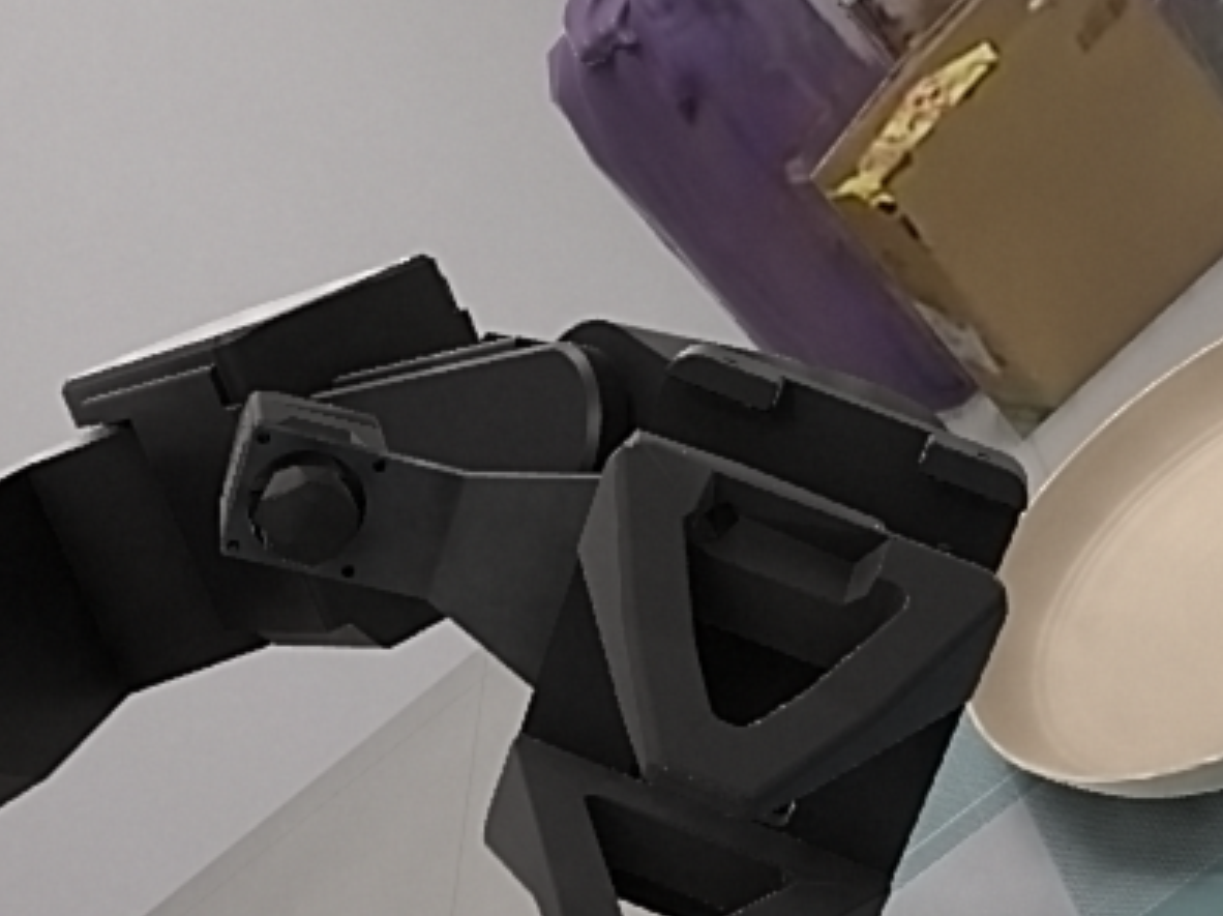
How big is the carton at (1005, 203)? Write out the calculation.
Real size ~ 34.4 cm
Edges: (900, 289), (1199, 46)
Size in pixels = sqrt((1199 - 900)**2 + (289 - 46)**2) = 385 px
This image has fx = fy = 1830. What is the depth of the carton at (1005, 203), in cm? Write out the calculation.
Distance from the camera = focal length * real size / size in pixels = 1830 * 34.4 / 385 = 163.5 cm
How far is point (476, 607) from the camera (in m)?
0.34
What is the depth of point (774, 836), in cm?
30.5
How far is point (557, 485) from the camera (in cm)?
32.9
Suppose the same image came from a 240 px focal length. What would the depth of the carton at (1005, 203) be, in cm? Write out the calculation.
Distance from the camera = focal length * real size / size in pixels = 240 * 34.4 / 385 = 21.4 cm
